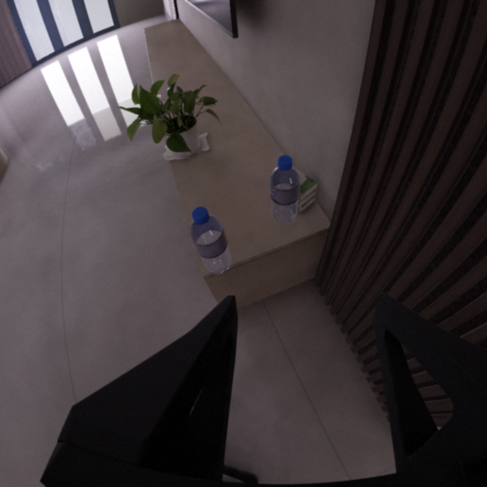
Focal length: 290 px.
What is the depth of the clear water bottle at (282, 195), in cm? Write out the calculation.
Real size ~ 6.4 cm
Opposite edges: (270, 195), (299, 195)
Size in pixels = 299 - 270 = 29 px
Depth = focal length * real size / size in pixels = 290 * 6.4 / 29 = 64.0 cm
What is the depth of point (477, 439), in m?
0.04
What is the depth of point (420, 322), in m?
0.08
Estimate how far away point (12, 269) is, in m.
0.94
